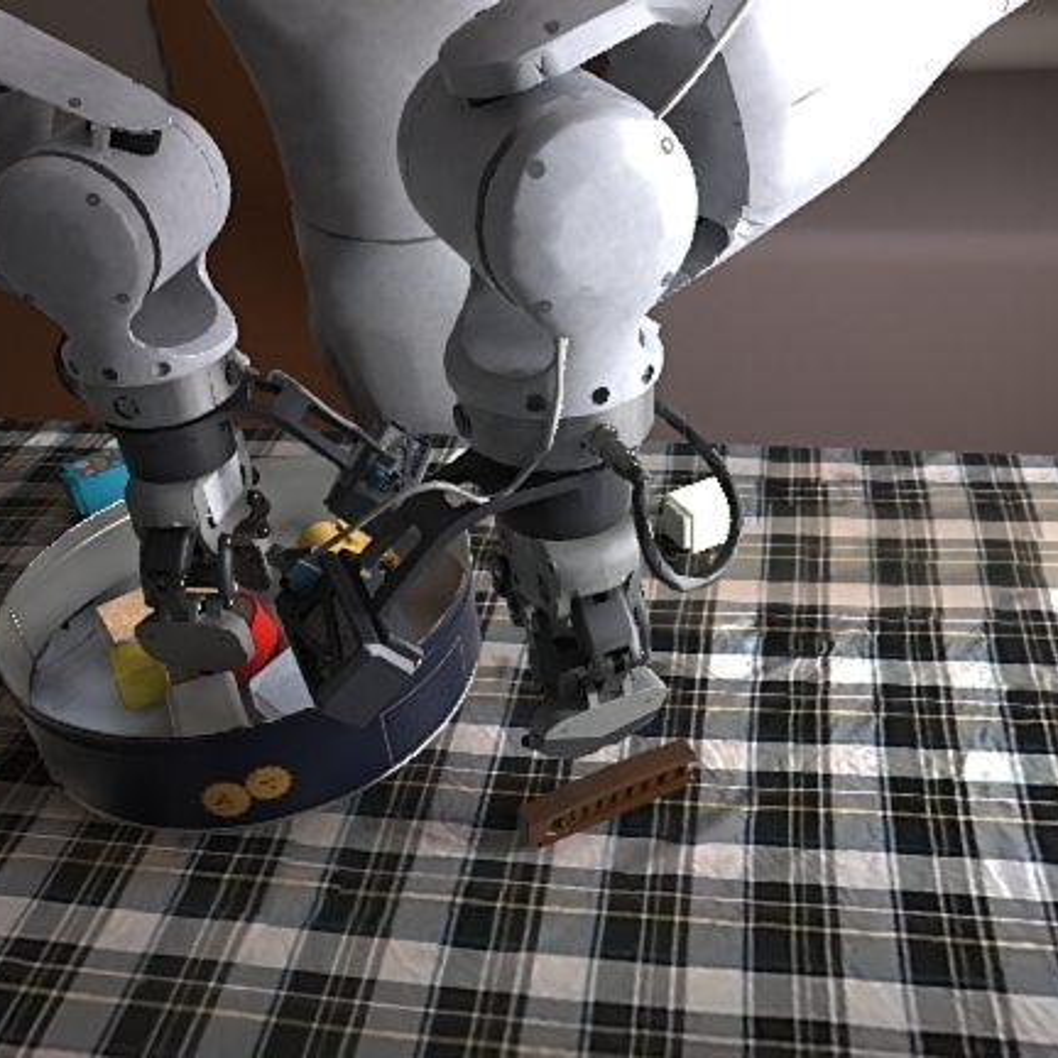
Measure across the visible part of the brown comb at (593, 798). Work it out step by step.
True size ≈ 9.7 cm
Opposite edges: (520, 830), (697, 754)
Size in pixels = sqrt((697 - 520)^2 + (830 - 754)^2) = 193 px
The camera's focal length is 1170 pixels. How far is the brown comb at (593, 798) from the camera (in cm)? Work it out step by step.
Depth = focal length * true size / size in pixels = 1170 * 9.7 / 193 = 58.8 cm
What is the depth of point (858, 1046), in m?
0.48
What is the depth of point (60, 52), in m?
0.51
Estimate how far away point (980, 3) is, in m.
0.43
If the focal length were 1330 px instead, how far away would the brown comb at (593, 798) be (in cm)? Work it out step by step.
Depth = focal length * true size / size in pixels = 1330 * 9.7 / 193 = 66.8 cm
